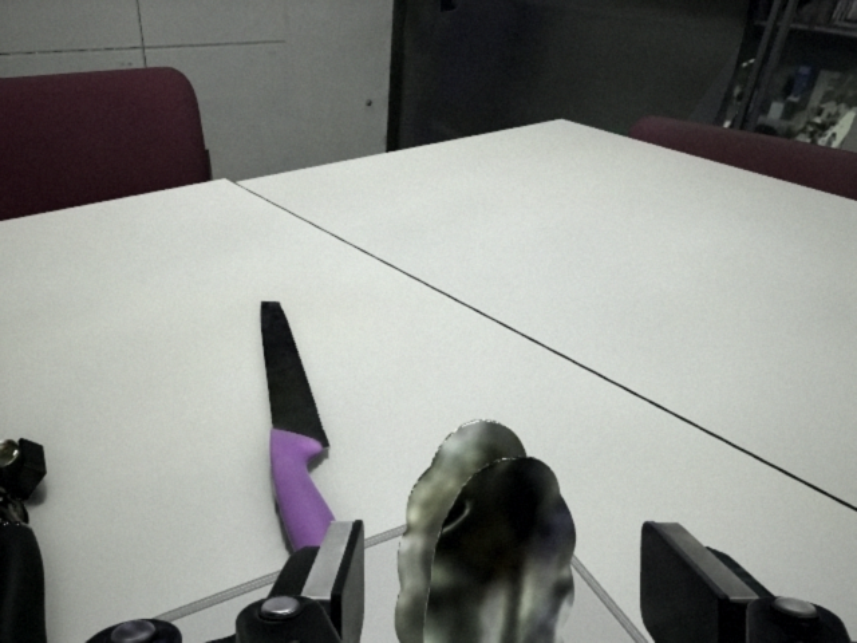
Euclidean distance, fingertips → the surface at (411, 504), in inches? Digits only.
=> 1.1
The surface at (405, 612) is on the left or the right of the end effector?
=> left
in the cam frame, jaws up or down toward the surface at (497, 456)
=> up
Given the gripper's current pointing direction, how far ahead of the fingertips is the surface at (497, 456), in inches? Digits only.
=> 1.0
how far ahead of the gripper tips is the surface at (405, 612) along its axis
Use inches. Digits only.
=> 1.1
In the wrist-mounted camera's picture, how far above or below the tool's aim does the surface at (405, 612) appear, in inches?
=> down by 1.0
